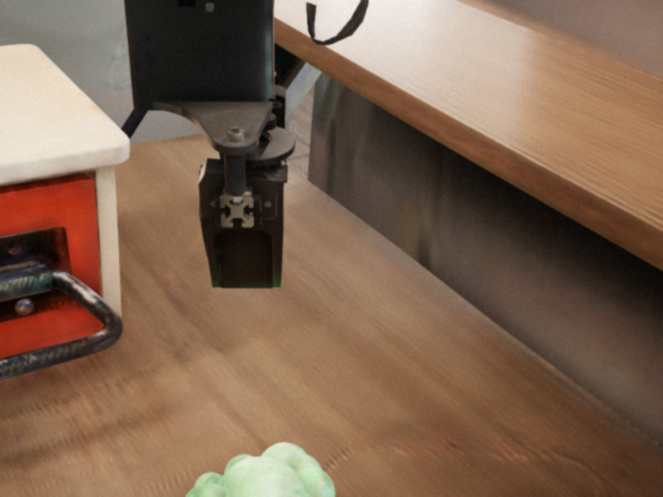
The photo places the spot at pixel (319, 154) at a depth of 144.9 centimetres.
Comparing the spot at pixel (212, 336) with the spot at pixel (47, 33), the nearer to the camera is the spot at pixel (212, 336).
The spot at pixel (183, 83) is at a depth of 30.3 centimetres.
The estimated depth of the spot at pixel (105, 445) from the camera is 40.3 centimetres.
Relative to the camera, the spot at pixel (85, 166) sits at a depth of 41.7 centimetres.
Between the spot at pixel (319, 154) and the spot at pixel (183, 83), the distance is 115.0 centimetres.
